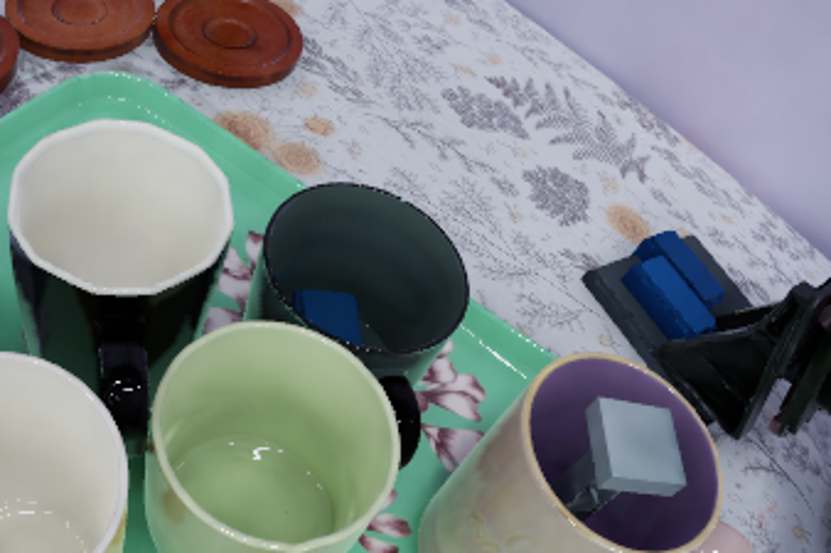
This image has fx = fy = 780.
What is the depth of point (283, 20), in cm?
52.8
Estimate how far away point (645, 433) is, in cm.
27.4
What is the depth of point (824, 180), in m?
0.682
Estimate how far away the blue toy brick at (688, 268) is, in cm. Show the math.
Physical size ≈ 6.7 cm
Endpoints: (647, 238), (725, 295)
Size in pixels = √((725 − 647)² + (295 − 238)²) = 97 px
Depth = focal length × physical size ÷ size in pixels = 780 × 6.7 ÷ 97 = 53.9 cm
